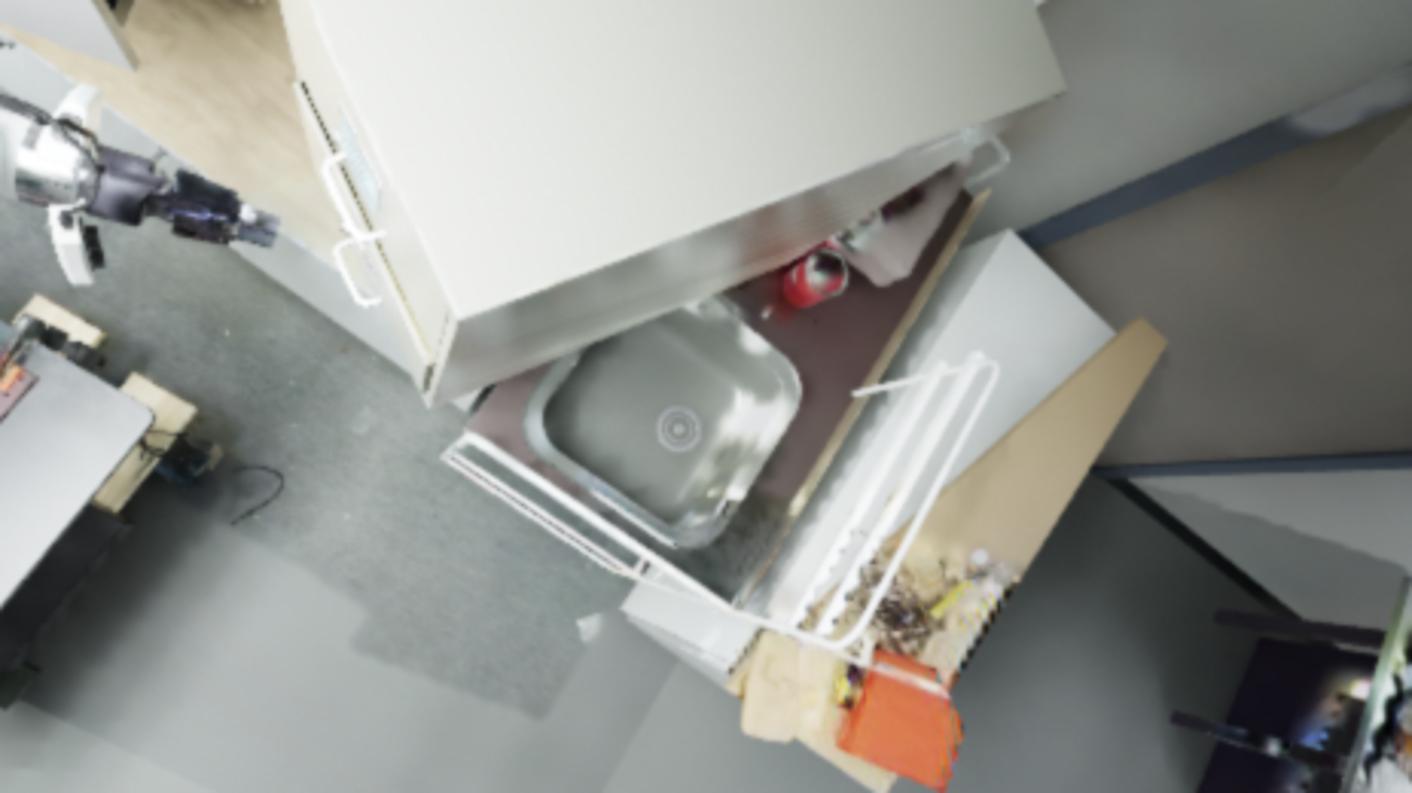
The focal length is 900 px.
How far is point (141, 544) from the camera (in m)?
2.038
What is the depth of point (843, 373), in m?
1.737
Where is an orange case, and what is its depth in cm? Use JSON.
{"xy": [919, 718], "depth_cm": 170.2}
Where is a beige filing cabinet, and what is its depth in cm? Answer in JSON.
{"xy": [699, 71], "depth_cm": 83.1}
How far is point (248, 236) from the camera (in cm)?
103.2
